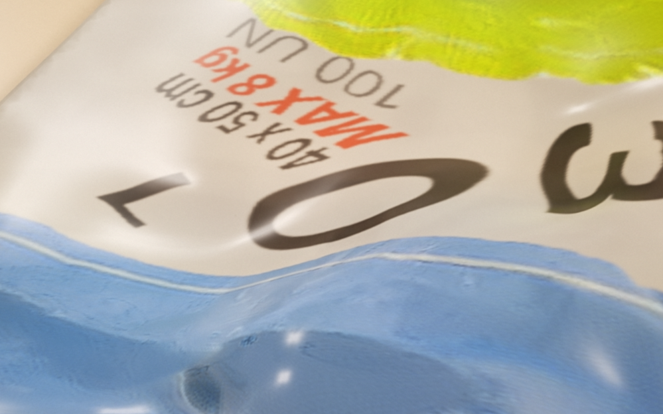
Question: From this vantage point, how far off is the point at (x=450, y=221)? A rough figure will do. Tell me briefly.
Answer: Looks like 4 feet.

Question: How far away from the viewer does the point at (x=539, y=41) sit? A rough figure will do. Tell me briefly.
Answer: Close to 4 feet.

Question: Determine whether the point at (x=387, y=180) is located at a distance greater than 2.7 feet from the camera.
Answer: yes

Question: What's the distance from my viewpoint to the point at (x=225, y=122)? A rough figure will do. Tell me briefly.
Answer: Around 4 feet.

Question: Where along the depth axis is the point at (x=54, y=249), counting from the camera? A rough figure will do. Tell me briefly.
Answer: Depth: 4 feet.

